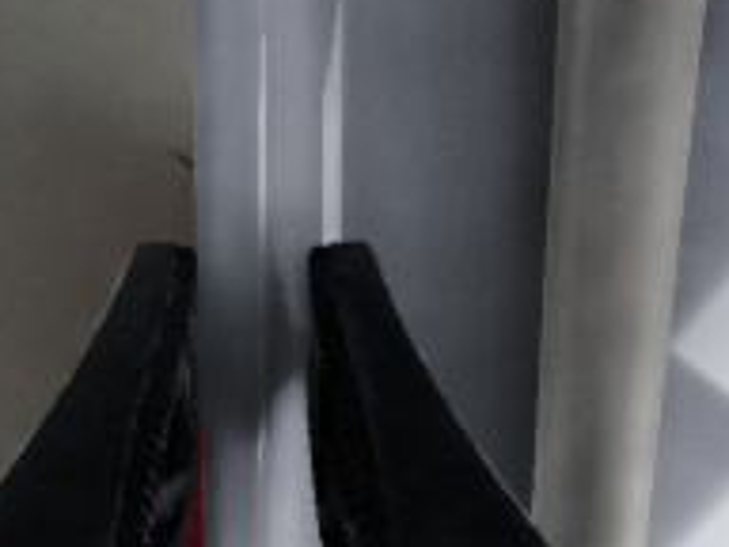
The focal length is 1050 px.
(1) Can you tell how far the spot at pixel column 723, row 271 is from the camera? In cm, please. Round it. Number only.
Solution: 15
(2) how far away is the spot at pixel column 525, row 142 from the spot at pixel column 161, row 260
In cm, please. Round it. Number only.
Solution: 5
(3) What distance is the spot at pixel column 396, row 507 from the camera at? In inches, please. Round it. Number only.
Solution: 3
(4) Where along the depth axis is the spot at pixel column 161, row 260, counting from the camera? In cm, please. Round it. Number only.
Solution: 11
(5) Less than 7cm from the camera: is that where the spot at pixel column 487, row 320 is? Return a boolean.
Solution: False
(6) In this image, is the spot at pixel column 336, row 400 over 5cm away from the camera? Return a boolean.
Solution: True
